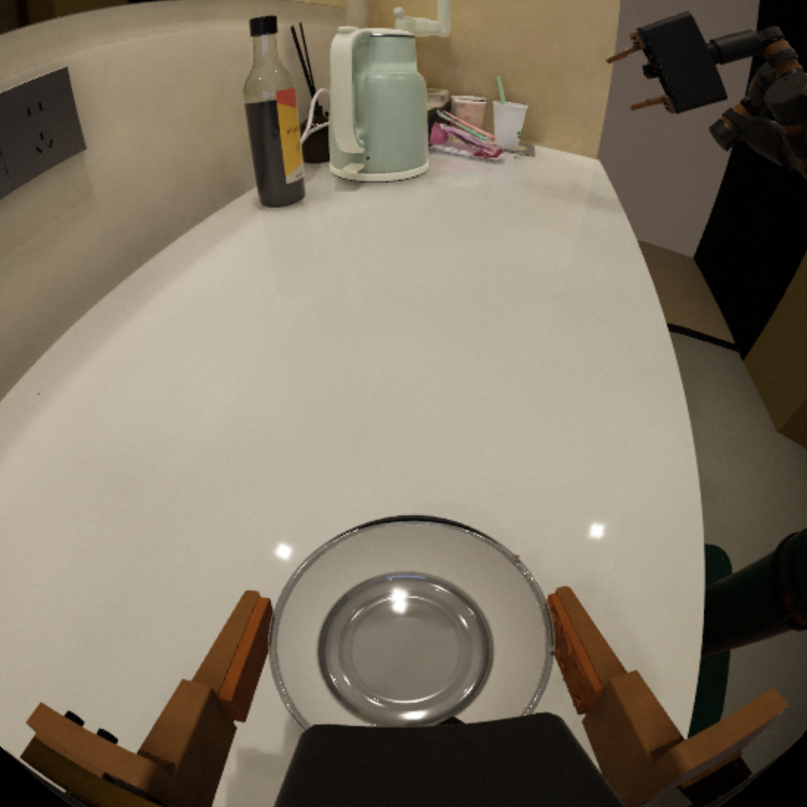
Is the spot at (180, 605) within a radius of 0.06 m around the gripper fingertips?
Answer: no
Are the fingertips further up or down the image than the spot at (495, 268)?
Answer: down
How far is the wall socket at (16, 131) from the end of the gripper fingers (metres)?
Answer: 0.416
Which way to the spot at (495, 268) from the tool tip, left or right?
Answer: right
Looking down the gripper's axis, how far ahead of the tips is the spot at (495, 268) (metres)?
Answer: 0.288
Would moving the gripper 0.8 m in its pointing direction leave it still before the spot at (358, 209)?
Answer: no
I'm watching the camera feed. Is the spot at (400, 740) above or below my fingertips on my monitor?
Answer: below
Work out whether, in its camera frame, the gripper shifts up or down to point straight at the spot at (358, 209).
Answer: up
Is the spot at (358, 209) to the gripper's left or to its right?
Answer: left
